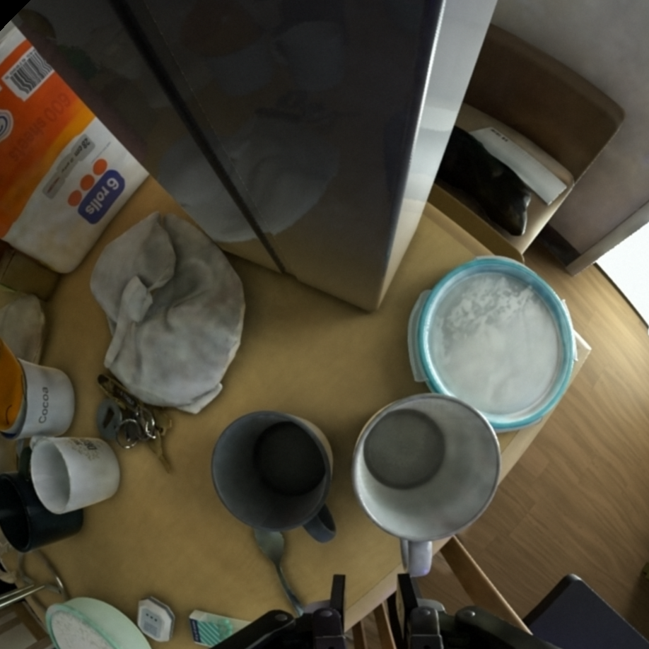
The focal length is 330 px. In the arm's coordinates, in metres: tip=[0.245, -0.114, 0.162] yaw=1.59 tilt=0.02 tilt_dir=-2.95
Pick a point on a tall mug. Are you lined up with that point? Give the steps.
Tall mug: pixel (402, 469)
Spot straight below the gripper: (367, 517)
Gap right in the picture ≈ 0.032 m
Gap up in the picture ≈ 0.048 m
Picture right, in the arm's axes = (cos(yaw), sin(yaw)) = (cos(1.59), sin(1.59)) = (-0.019, 1.000)
Picture up, in the arm's axes = (-sin(yaw), cos(yaw)) = (-1.000, -0.019)
Move = gap right × picture right + gap up × picture up = 0.032 × (-0.019, 1.000) + 0.048 × (-1.000, -0.019) = (-0.049, 0.031) m
Target = tip + move = (0.245, -0.114) + (-0.049, 0.031) = (0.196, -0.083) m
Length of the move = √((-0.049)² + 0.031²) = 0.058 m
Lined up (within 0.02 m)? 0.058 ≥ 0.02, so no
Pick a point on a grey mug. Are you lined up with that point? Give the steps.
Grey mug: pixel (273, 483)
Spot straight below the gripper: (367, 517)
Gap right in the picture ≈ -0.087 m
Gap up in the picture ≈ 0.033 m
Picture right, in the arm's axes = (cos(yaw), sin(yaw)) = (cos(1.59), sin(1.59)) = (-0.019, 1.000)
Picture up, in the arm's axes = (-sin(yaw), cos(yaw)) = (-1.000, -0.019)
Move = gap right × picture right + gap up × picture up = -0.087 × (-0.019, 1.000) + 0.033 × (-1.000, -0.019) = (-0.031, -0.088) m
Target = tip + move = (0.245, -0.114) + (-0.031, -0.088) = (0.214, -0.202) m
Length of the move = √((-0.031)² + (-0.088)²) = 0.093 m
Lined up (within 0.02 m)? 0.093 ≥ 0.02, so no
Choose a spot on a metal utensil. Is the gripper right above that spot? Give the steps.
Metal utensil: pixel (264, 539)
Spot straight below the gripper: (367, 517)
Gap right in the picture ≈ -0.101 m
Gap up in the picture ≈ -0.027 m
Picture right, in the arm's axes = (cos(yaw), sin(yaw)) = (cos(1.59), sin(1.59)) = (-0.019, 1.000)
Picture up, in the arm's axes = (-sin(yaw), cos(yaw)) = (-1.000, -0.019)
Move = gap right × picture right + gap up × picture up = -0.101 × (-0.019, 1.000) + (-0.027) × (-1.000, -0.019) = (0.029, -0.100) m
Target = tip + move = (0.245, -0.114) + (0.029, -0.100) = (0.274, -0.214) m
Length of the move = √(0.029² + (-0.100)²) = 0.104 m
Lined up (within 0.02 m)? 0.104 ≥ 0.02, so no
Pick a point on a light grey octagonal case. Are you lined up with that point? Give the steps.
Light grey octagonal case: pixel (148, 615)
Spot straight below the gripper: (367, 517)
Gap right in the picture ≈ -0.249 m
Gap up in the picture ≈ -0.150 m
Picture right, in the arm's axes = (cos(yaw), sin(yaw)) = (cos(1.59), sin(1.59)) = (-0.019, 1.000)
Picture up, in the arm's axes = (-sin(yaw), cos(yaw)) = (-1.000, -0.019)
Move = gap right × picture right + gap up × picture up = -0.249 × (-0.019, 1.000) + (-0.150) × (-1.000, -0.019) = (0.155, -0.246) m
Target = tip + move = (0.245, -0.114) + (0.155, -0.246) = (0.400, -0.360) m
Length of the move = √(0.155² + (-0.246)²) = 0.291 m
Lined up (within 0.02 m)? 0.291 ≥ 0.02, so no
